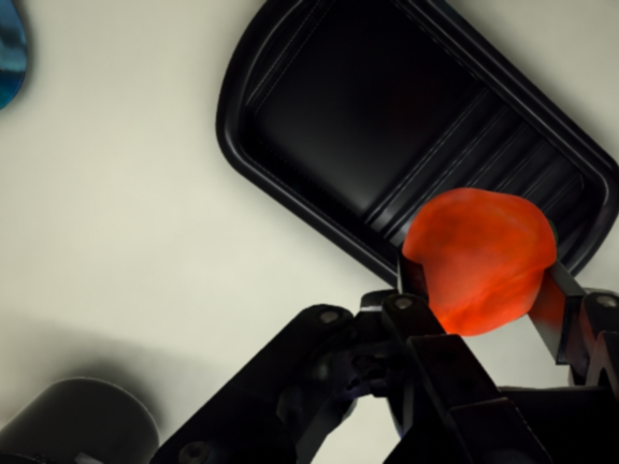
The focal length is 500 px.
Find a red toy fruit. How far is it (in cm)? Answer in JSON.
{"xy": [481, 279], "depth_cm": 14.5}
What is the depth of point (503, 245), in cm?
14.2
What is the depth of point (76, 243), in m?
0.36
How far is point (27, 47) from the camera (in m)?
0.31
